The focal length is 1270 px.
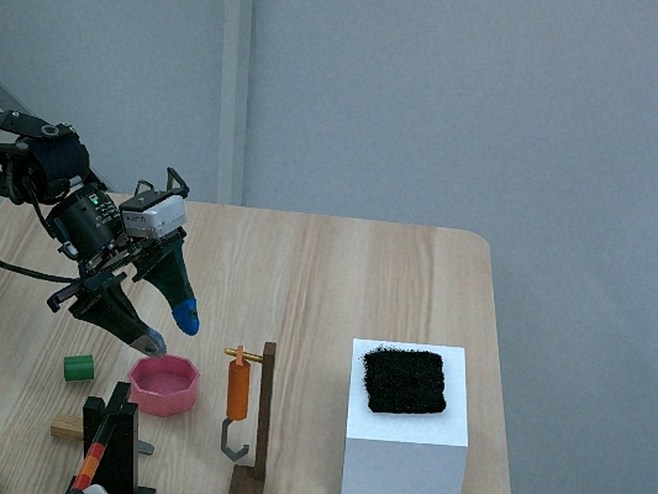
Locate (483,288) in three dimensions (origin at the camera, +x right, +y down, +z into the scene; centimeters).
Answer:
(18.0, 4.8, 147.4)

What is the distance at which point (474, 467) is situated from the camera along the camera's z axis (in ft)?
3.94

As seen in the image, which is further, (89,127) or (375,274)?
(89,127)

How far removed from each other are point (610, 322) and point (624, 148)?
24.5cm

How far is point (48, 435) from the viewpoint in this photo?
118.8 cm

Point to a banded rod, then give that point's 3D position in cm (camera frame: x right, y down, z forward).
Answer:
(85, 474), at (-19.4, 18.1, 100.6)

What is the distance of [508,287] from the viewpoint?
184.4cm

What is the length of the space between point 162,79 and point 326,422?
4.821 ft

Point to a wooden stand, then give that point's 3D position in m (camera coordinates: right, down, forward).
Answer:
(251,479), at (-0.070, 0.210, 1.144)

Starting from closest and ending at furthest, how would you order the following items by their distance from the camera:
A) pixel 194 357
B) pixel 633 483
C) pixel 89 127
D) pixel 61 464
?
pixel 61 464
pixel 194 357
pixel 633 483
pixel 89 127

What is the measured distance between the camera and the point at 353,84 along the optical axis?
2032 millimetres

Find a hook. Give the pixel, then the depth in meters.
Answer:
(236, 393), 1.094 meters

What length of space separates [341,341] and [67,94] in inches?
71.42

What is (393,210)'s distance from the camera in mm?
2030

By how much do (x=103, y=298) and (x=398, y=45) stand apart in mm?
953

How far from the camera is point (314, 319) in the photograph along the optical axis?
1390 mm

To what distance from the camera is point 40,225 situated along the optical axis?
1509 millimetres

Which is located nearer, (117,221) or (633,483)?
(117,221)

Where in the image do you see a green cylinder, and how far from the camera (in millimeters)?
(84, 372), 1248 millimeters

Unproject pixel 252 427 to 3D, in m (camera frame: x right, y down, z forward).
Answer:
(-0.074, 0.175, 1.223)

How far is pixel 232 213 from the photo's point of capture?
1.57 metres
